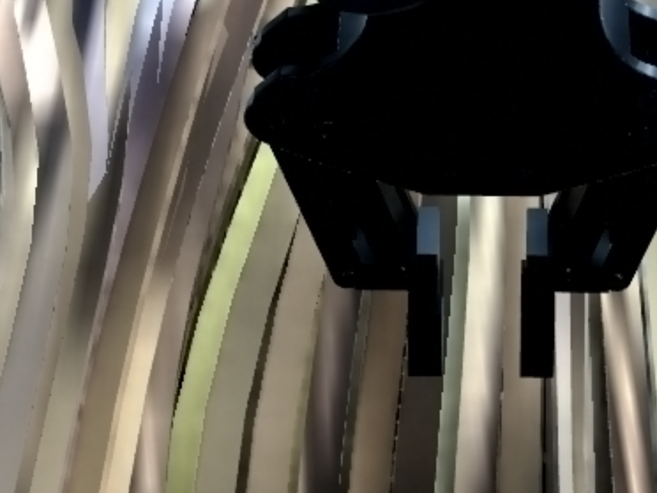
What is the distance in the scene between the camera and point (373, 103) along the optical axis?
55.2 centimetres

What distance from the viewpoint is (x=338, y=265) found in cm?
58.1

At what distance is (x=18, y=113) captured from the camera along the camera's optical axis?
0.715 m

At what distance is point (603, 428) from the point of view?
62.4 cm

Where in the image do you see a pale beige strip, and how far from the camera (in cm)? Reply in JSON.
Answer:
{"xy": [483, 281], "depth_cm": 65.0}

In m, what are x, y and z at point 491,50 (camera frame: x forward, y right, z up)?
(0.543, 0.030, 0.036)

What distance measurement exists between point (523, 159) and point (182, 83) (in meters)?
0.174

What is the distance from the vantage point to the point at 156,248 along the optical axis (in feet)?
2.180

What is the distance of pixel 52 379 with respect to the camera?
0.634 m

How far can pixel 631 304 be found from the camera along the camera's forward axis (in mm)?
642

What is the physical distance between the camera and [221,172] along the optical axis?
68.7cm

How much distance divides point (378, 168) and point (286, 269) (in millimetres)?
101

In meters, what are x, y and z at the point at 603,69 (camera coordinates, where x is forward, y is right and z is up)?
(0.544, 0.051, 0.033)
